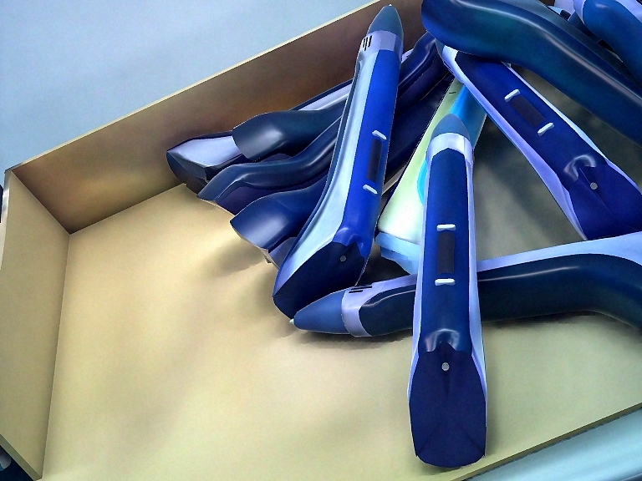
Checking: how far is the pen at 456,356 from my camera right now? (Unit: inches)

Approximately 17.1 inches

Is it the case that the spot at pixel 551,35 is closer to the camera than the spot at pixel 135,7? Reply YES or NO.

YES

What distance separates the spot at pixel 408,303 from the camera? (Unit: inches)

Approximately 20.1 inches

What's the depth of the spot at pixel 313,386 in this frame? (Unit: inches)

Approximately 20.5 inches

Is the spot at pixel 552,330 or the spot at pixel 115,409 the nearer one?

The spot at pixel 552,330

